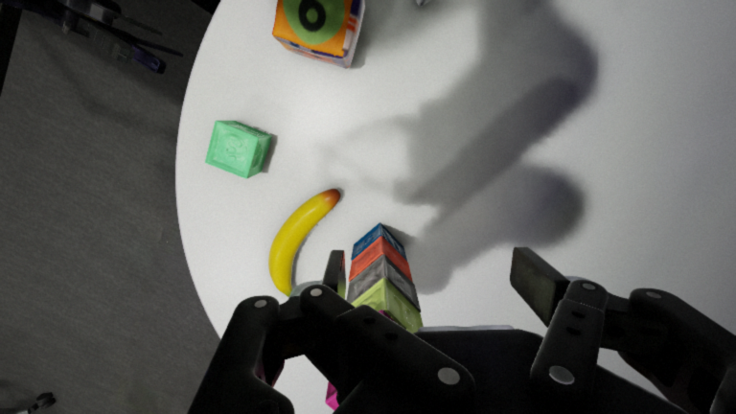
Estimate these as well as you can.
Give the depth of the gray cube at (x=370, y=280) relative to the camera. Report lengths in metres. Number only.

0.320

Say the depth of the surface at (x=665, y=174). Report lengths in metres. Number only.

0.425

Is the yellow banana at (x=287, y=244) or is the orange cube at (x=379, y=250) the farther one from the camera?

yellow banana

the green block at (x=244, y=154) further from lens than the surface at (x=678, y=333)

yep

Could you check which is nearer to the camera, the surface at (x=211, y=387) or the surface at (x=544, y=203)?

surface at (x=211, y=387)

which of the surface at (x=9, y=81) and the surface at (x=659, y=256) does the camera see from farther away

surface at (x=9, y=81)

